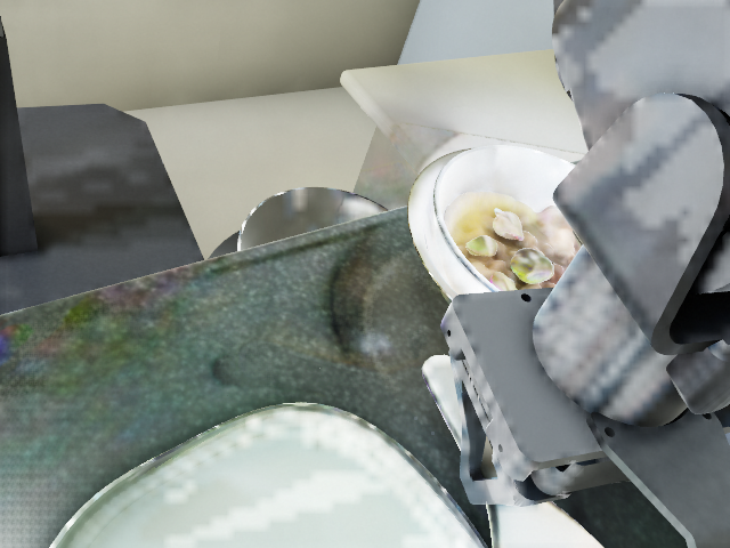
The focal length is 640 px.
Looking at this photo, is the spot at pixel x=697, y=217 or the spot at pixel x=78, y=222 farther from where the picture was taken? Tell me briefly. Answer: It would be the spot at pixel x=78, y=222.
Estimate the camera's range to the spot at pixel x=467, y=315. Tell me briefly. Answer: I'd say 22.0 cm.
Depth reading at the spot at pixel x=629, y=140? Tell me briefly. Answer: Close to 15.9 cm.
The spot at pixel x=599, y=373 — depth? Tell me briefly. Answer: About 19.3 cm from the camera.
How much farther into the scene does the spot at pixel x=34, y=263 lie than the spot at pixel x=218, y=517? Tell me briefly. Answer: It's 65.2 cm deeper.
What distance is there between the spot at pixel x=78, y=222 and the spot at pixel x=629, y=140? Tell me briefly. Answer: Estimated: 98.9 cm.
